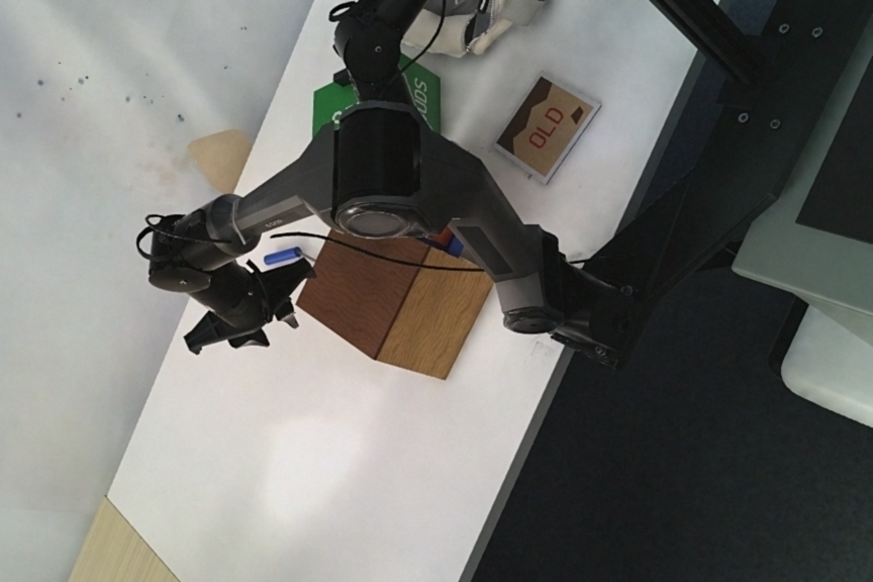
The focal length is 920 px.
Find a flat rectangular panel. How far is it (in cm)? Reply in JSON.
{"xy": [557, 130], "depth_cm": 115.0}
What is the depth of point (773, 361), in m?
1.494
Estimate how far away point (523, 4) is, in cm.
116.9
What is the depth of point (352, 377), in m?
1.296
